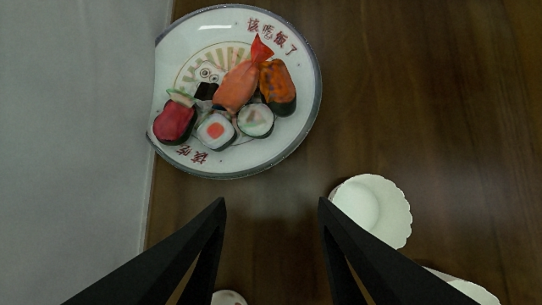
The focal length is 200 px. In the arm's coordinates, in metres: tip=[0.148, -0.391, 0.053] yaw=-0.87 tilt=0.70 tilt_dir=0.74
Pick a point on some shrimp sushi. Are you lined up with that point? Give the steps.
Shrimp sushi: pixel (229, 91)
Going straight down, the gripper lands at: (275, 197)
Offset right in the picture ~ -0.042 m
Offset up in the picture ~ 0.099 m
Picture right, in the arm's axes = (cos(yaw), sin(yaw)) = (cos(-0.87), sin(-0.87)) = (0.645, -0.764)
Picture up, in the arm's axes = (-sin(yaw), cos(yaw)) = (0.764, 0.645)
Move = offset right * picture right + offset up * picture up = -0.042 * (0.645, -0.764) + 0.099 * (0.764, 0.645) = (0.049, 0.096) m
New position = tip + move = (0.148, -0.391) + (0.049, 0.096) = (0.197, -0.295) m
Distance to move = sqrt(0.049**2 + 0.096**2) = 0.108 m
Lined up (within 0.02 m)? 0.108 >= 0.02, so no
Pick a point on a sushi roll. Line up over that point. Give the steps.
Sushi roll: pixel (261, 124)
Going straight down, the gripper lands at: (275, 197)
Offset right in the picture ~ -0.012 m
Offset up in the picture ~ 0.068 m
Picture right, in the arm's axes = (cos(yaw), sin(yaw)) = (cos(-0.87), sin(-0.87)) = (0.645, -0.764)
Picture up, in the arm's axes = (-sin(yaw), cos(yaw)) = (0.764, 0.645)
Move = offset right * picture right + offset up * picture up = -0.012 * (0.645, -0.764) + 0.068 * (0.764, 0.645) = (0.044, 0.053) m
New position = tip + move = (0.148, -0.391) + (0.044, 0.053) = (0.192, -0.338) m
Distance to move = sqrt(0.044**2 + 0.053**2) = 0.069 m
Lined up before moving (within 0.02 m)? 0.069 >= 0.02, so no
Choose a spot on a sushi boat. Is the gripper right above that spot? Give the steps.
Sushi boat: pixel (277, 94)
Going straight down, the gripper lands at: (275, 197)
Offset right in the picture ~ 0.004 m
Offset up in the picture ~ 0.091 m
Picture right, in the arm's axes = (cos(yaw), sin(yaw)) = (cos(-0.87), sin(-0.87)) = (0.645, -0.764)
Picture up, in the arm's axes = (-sin(yaw), cos(yaw)) = (0.764, 0.645)
Move = offset right * picture right + offset up * picture up = 0.004 * (0.645, -0.764) + 0.091 * (0.764, 0.645) = (0.072, 0.056) m
New position = tip + move = (0.148, -0.391) + (0.072, 0.056) = (0.220, -0.335) m
Distance to move = sqrt(0.072**2 + 0.056**2) = 0.091 m
Lined up (within 0.02 m)? 0.091 >= 0.02, so no
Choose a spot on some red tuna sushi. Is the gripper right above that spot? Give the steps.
Red tuna sushi: pixel (177, 123)
Going straight down, the gripper lands at: (275, 197)
Offset right in the picture ~ -0.090 m
Offset up in the picture ~ 0.070 m
Picture right, in the arm's axes = (cos(yaw), sin(yaw)) = (cos(-0.87), sin(-0.87)) = (0.645, -0.764)
Picture up, in the arm's axes = (-sin(yaw), cos(yaw)) = (0.764, 0.645)
Move = offset right * picture right + offset up * picture up = -0.090 * (0.645, -0.764) + 0.070 * (0.764, 0.645) = (-0.005, 0.114) m
New position = tip + move = (0.148, -0.391) + (-0.005, 0.114) = (0.143, -0.277) m
Distance to move = sqrt((-0.005)**2 + 0.114**2) = 0.114 m
Lined up (within 0.02 m)? 0.114 >= 0.02, so no
